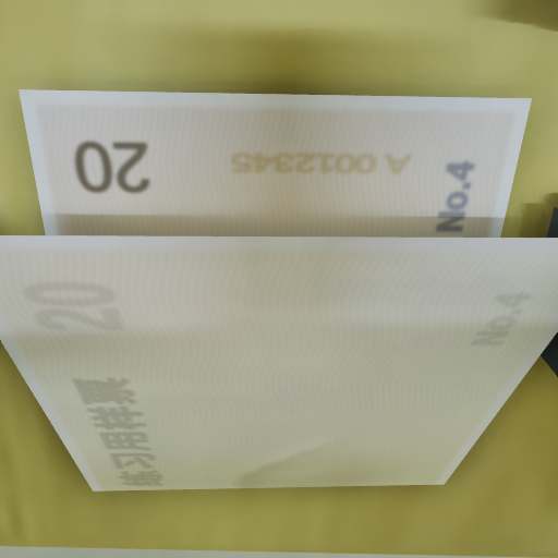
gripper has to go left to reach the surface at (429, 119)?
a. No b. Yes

a

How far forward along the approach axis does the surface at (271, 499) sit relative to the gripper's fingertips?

0.9 cm

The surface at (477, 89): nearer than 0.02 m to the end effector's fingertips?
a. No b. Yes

a

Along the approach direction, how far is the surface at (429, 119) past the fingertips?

0.6 cm

